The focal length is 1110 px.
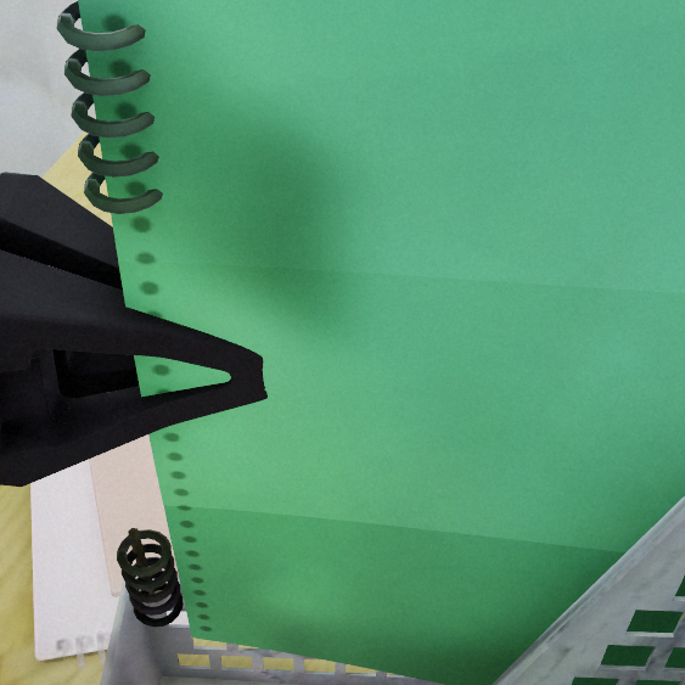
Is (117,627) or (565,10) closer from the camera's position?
(565,10)

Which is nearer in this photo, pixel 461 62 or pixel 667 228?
pixel 461 62

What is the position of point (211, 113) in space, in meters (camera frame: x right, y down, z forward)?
(-0.026, -0.045, 0.218)

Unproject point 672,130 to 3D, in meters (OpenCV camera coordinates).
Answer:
(0.065, -0.042, 0.217)

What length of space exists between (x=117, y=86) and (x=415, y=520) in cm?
16.1

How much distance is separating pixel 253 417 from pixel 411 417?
0.134ft

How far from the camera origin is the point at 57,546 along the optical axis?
1.787ft

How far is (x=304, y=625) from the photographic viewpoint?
379 mm

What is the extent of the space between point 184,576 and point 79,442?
0.321 feet

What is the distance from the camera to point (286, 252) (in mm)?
243

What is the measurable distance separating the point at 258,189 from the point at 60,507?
372 mm

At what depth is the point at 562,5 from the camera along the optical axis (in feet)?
0.653

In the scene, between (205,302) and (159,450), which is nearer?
(205,302)

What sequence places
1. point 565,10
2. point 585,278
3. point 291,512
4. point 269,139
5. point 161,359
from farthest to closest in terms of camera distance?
point 291,512 > point 161,359 > point 585,278 > point 269,139 > point 565,10

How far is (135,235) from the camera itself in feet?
0.789

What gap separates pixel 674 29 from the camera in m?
0.202

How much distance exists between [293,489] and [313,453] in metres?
0.020

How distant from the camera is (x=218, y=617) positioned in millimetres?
383

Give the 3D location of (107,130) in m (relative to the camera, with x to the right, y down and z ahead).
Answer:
(-0.045, -0.041, 0.214)

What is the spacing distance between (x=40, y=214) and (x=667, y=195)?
5.61 inches

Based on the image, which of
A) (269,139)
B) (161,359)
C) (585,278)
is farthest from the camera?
(161,359)

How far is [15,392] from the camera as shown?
268mm

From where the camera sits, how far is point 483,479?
300mm
